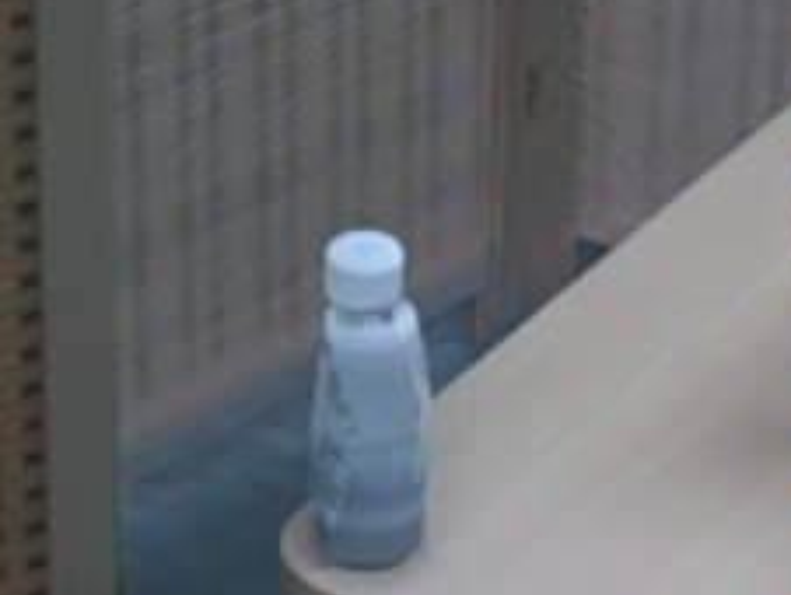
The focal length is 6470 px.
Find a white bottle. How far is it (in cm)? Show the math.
Location: (362, 376)
Edge pixels: (311, 429), (429, 434)
Span in pixels = √((429 − 311)² + (434 − 429)²) = 118 px
True span ≈ 5.6 cm
Depth = focal length × true span / span in pixels = 6470 × 5.6 / 118 = 307.1 cm
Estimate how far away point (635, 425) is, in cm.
324.0
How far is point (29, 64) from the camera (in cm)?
282.0
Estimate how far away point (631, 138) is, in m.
4.581
